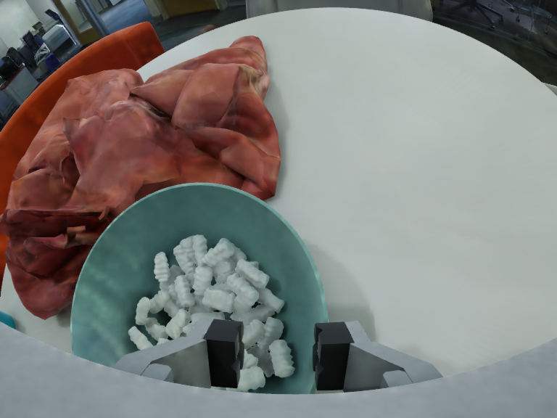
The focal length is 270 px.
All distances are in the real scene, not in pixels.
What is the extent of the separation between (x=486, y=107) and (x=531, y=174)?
0.10m

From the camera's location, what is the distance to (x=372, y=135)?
0.796 ft

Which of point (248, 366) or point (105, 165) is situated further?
point (105, 165)

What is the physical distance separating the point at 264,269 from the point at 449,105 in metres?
0.26

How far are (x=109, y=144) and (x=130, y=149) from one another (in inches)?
0.87

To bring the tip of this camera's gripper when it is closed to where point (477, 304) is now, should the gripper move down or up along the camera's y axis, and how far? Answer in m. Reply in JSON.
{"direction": "down", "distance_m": 0.025}

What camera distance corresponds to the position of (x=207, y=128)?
8.25 inches

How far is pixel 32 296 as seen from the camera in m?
0.18

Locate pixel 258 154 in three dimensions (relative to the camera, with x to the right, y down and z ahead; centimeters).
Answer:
(-1.6, -4.5, 21.9)

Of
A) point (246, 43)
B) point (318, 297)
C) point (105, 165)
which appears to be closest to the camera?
point (318, 297)

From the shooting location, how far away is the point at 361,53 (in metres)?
0.31

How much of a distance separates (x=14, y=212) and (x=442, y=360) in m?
0.34

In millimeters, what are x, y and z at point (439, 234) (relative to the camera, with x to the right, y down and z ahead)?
(126, 20, 186)

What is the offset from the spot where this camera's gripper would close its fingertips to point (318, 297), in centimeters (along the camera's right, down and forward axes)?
(2.0, -0.1, 4.4)

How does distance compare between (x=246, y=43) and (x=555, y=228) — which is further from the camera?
(x=246, y=43)

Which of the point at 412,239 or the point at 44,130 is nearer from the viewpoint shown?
the point at 412,239

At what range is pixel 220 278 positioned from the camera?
192 mm

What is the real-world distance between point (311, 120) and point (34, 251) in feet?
0.94

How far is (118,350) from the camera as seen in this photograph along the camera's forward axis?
6.39 inches

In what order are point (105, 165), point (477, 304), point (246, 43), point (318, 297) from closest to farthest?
point (318, 297)
point (477, 304)
point (105, 165)
point (246, 43)

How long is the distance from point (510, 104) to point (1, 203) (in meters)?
1.23

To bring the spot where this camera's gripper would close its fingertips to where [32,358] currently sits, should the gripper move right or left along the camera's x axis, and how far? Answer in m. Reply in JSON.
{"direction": "left", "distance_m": 0.047}

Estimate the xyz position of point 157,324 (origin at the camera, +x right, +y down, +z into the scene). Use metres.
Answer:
(-0.092, 0.088, 0.179)

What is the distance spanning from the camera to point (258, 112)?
241 millimetres

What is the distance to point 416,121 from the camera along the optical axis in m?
0.24

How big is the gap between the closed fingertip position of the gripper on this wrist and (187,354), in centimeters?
3.6

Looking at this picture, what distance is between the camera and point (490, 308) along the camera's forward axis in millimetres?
150
